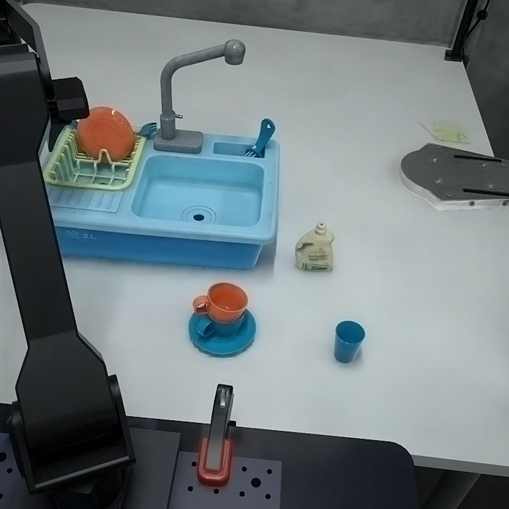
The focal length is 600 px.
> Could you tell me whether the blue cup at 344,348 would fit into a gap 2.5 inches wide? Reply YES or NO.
YES
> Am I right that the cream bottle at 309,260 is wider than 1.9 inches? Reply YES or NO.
YES
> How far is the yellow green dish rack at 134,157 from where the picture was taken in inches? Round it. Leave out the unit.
39
